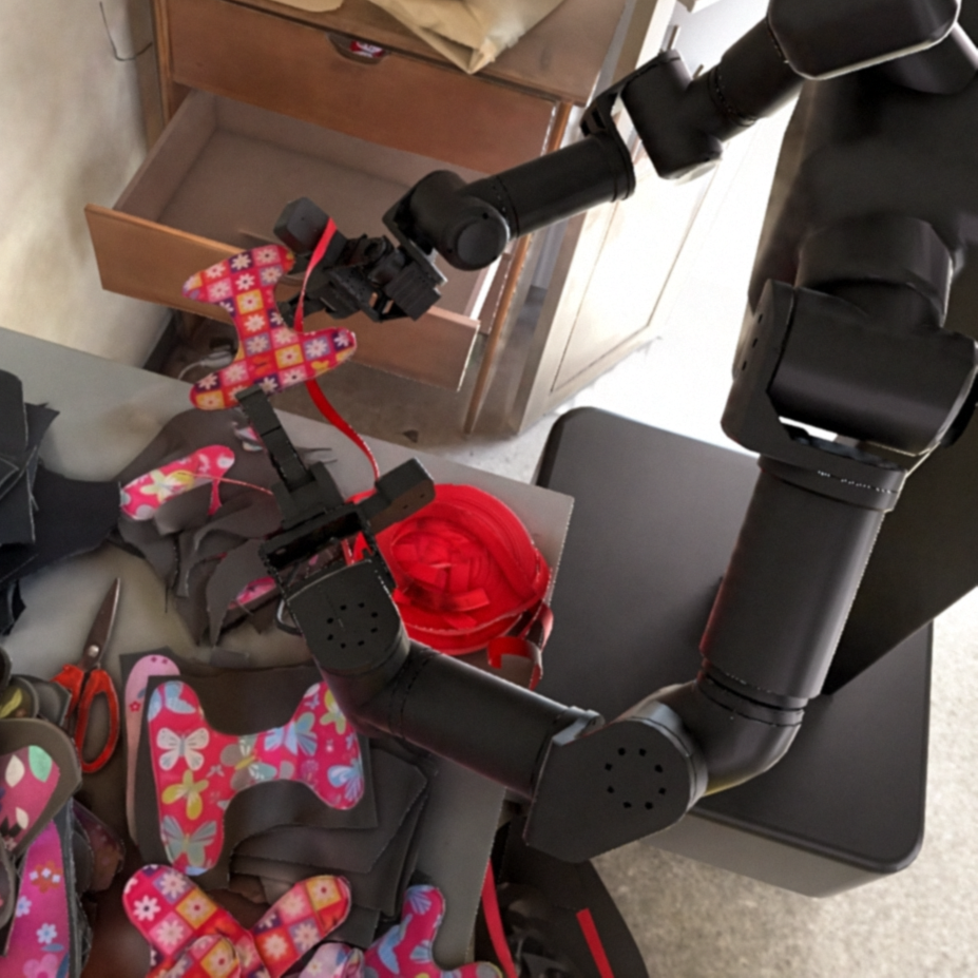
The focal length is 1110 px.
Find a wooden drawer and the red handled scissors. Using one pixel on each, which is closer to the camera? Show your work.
Wooden drawer: pixel (403, 93), depth ≈ 143.4 cm
Red handled scissors: pixel (97, 683), depth ≈ 108.7 cm
Depths: 108.7 < 143.4
Closer to the camera: red handled scissors
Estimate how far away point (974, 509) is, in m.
1.092
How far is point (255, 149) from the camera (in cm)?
169.2
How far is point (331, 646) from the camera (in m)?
0.871
